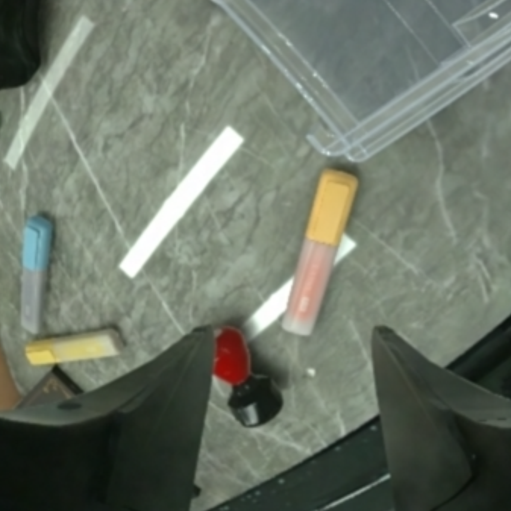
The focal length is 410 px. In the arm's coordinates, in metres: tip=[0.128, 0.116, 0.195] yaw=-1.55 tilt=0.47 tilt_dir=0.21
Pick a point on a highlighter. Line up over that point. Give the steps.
Highlighter: pixel (320, 260)
Spot straight below the gripper: (316, 212)
Error right in the picture ≈ 0.002 m
Error up in the picture ≈ -0.031 m
Picture right, in the arm's axes = (cos(yaw), sin(yaw)) = (cos(-1.55), sin(-1.55)) = (0.021, -1.000)
Picture up, in the arm's axes = (-sin(yaw), cos(yaw)) = (1.000, 0.021)
Move = error right × picture right + error up × picture up = 0.002 × (0.021, -1.000) + (-0.031) × (1.000, 0.021) = (-0.031, -0.003) m
Goal = tip + move = (0.128, 0.116) + (-0.031, -0.003) = (0.097, 0.113) m
Distance to move = √((-0.031)² + (-0.003)²) = 0.031 m
Lined up before moving (within 0.02 m)? 0.031 ≥ 0.02, so no
